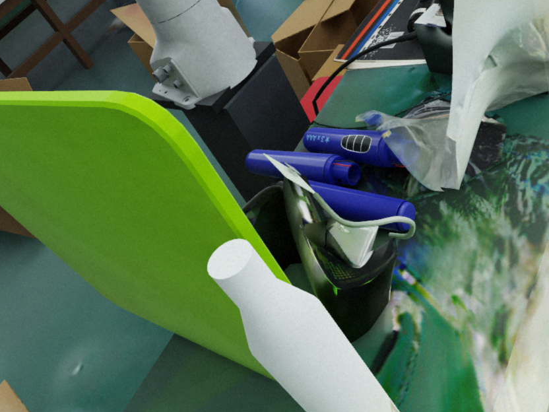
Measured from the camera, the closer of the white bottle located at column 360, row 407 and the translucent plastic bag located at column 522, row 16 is the white bottle.
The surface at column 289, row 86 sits 1.038 m from the camera.
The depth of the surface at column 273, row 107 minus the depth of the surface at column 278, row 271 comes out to 0.680 m.
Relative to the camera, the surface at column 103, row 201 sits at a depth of 0.394 m.
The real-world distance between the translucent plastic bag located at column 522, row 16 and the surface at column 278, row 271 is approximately 0.286 m.
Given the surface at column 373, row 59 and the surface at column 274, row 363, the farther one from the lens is the surface at column 373, row 59.
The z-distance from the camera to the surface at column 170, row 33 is 0.911 m.
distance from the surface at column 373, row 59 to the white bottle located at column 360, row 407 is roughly 0.617 m
